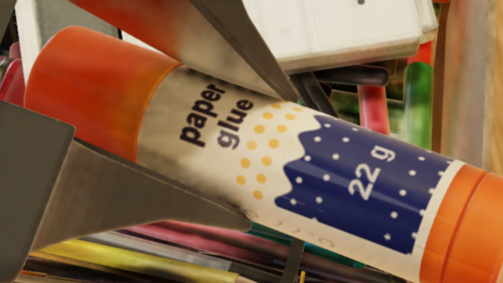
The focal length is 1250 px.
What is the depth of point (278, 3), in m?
0.41
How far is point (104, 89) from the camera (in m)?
0.25
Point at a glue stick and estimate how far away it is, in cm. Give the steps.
Position in the image: (411, 208)
Opposite edges: (310, 243), (354, 124)
Span in the image = sqrt((354 - 310)**2 + (243 - 124)**2) = 127 px
Real span ~ 2.5 cm
Depth = focal length * real span / span in the image = 1250 * 2.5 / 127 = 24.6 cm
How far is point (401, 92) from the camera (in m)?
0.45
